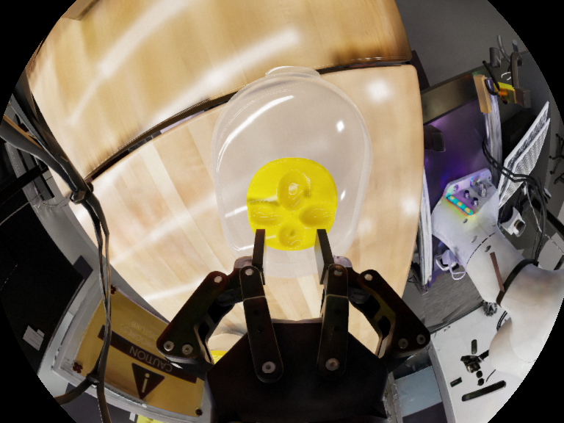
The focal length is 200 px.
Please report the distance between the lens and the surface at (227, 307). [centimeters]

11.4 cm

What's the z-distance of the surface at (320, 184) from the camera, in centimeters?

17.2 cm

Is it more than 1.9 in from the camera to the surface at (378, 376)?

yes

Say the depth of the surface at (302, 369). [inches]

2.6 in

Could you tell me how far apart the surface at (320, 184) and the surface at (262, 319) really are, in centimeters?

12.3 cm

